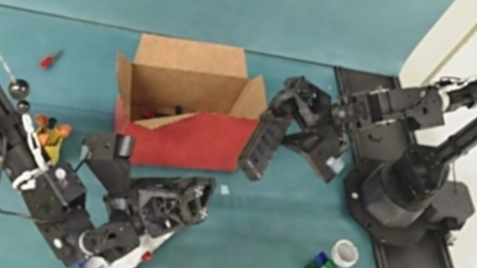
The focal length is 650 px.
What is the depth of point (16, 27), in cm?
133.9
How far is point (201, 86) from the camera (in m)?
1.32
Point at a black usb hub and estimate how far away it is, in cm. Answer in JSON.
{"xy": [259, 144], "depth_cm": 105.8}
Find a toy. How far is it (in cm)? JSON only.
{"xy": [321, 265], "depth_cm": 124.4}
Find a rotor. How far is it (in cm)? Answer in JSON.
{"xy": [64, 133], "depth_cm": 113.2}
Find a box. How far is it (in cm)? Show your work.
Pixel: (194, 84)
Edge pixels: (185, 166), (195, 41)
Size in the image = sqrt((195 - 185)**2 + (166 - 41)**2) = 125 px
Physical size ~ 24.7 cm
Distance from the camera = focal length * physical size / size in the image = 650 * 24.7 / 125 = 128.4 cm
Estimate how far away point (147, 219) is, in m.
0.83
